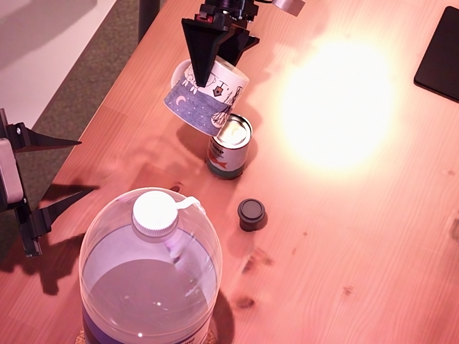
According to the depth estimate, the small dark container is 1.4m from the camera.
